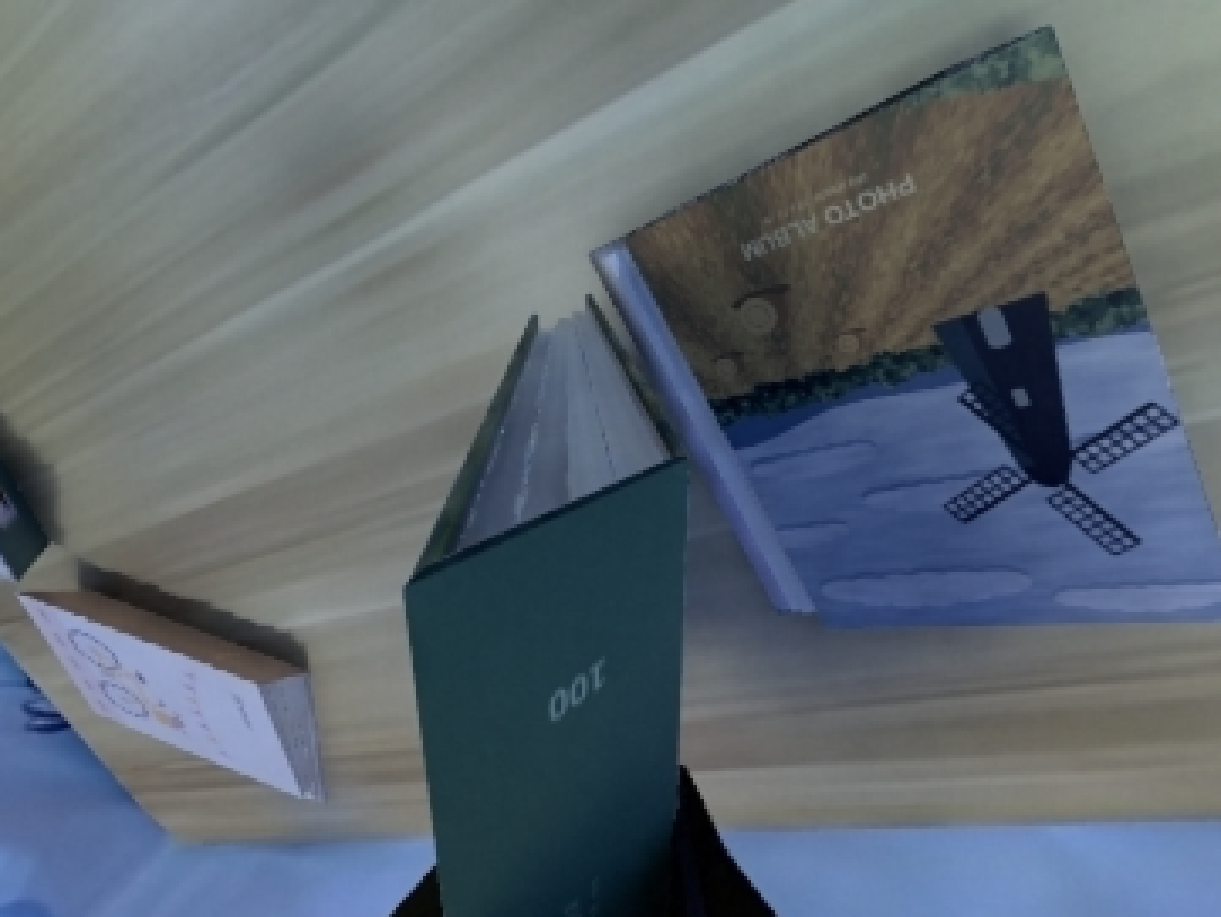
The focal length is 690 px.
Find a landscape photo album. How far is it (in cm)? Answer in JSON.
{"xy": [989, 407], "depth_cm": 20.6}
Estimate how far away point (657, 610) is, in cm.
11.3
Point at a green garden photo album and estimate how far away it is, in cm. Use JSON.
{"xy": [539, 759], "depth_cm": 9.9}
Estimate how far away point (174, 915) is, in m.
0.511
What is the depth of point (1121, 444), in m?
0.193
